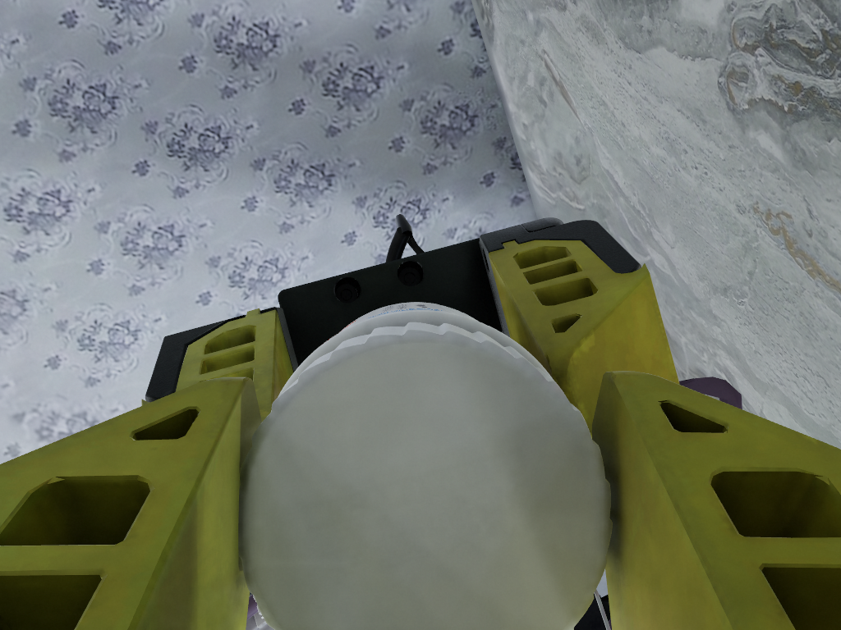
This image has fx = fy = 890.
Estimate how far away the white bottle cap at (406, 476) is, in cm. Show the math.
Actual size ≈ 3.9 cm
Edges: (239, 476), (605, 476)
Apparent size = 605 - 239 = 366 px
Depth = focal length · actual size / apparent size = 890 · 3.9 / 366 = 9.5 cm
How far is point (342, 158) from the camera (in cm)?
72.1
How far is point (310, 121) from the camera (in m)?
0.705
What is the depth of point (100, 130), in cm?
66.6
